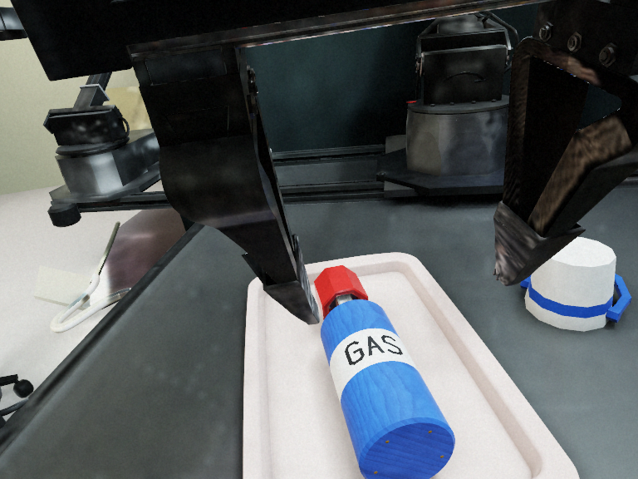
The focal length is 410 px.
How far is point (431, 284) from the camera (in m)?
0.314
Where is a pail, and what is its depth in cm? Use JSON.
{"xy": [561, 295], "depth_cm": 26.6}
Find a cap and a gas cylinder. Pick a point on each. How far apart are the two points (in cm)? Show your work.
Cap: at (343, 279), depth ~ 28.5 cm
Gas cylinder: at (376, 404), depth ~ 18.1 cm
Offset in the image plane ~ 4.6 cm
Depth offset = 28.5 - 18.1 = 10.4 cm
Straight-line distance = sqrt(offset in the image plane**2 + depth offset**2) = sqrt(4.6**2 + 10.4**2) = 11.4 cm
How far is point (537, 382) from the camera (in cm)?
23.7
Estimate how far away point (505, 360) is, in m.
0.254
